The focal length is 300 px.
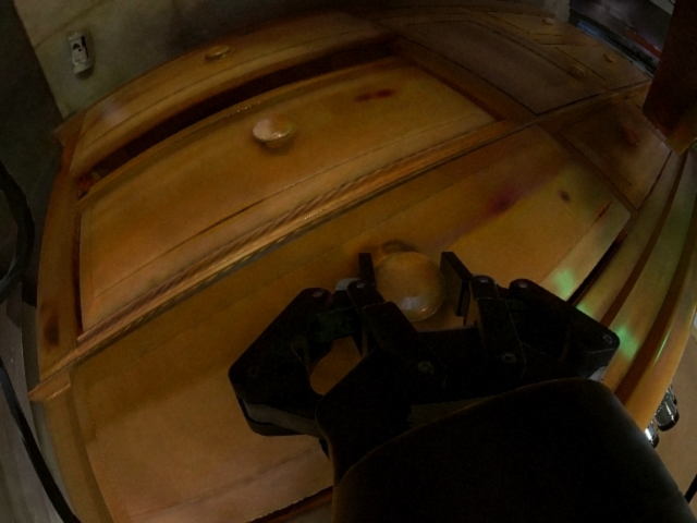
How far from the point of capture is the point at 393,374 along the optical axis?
3.20 inches

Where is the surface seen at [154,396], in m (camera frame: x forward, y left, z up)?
(0.151, 0.124, -0.086)

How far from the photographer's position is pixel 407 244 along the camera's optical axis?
19.8 centimetres

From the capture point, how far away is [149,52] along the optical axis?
438mm

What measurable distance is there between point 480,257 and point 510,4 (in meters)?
1.20

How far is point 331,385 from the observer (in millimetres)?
156

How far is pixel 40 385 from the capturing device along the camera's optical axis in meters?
0.16

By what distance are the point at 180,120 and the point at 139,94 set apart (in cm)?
16.8

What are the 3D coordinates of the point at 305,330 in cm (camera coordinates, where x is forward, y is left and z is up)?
(10.6, 1.5, -2.5)

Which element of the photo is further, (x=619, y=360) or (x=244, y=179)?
(x=244, y=179)

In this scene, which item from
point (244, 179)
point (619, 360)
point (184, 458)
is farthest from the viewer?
point (244, 179)

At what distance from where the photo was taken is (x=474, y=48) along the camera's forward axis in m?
0.45

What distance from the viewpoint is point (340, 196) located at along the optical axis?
0.828ft

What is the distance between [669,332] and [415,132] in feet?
1.04

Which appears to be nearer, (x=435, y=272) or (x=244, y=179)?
(x=435, y=272)

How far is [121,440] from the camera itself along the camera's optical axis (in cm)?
13.4

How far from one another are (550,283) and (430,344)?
0.15 m
